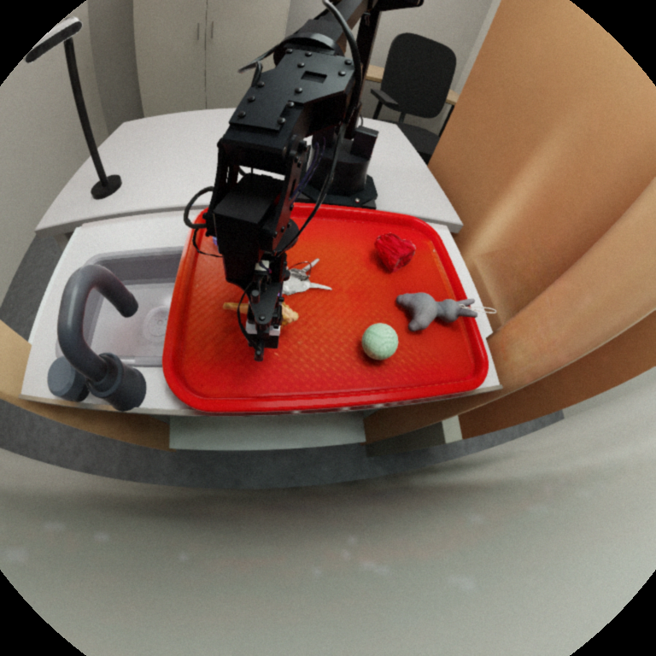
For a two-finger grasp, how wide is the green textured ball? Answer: 39 millimeters
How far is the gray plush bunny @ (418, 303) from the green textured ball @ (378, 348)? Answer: 93 millimeters
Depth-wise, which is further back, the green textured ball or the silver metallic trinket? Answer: The silver metallic trinket
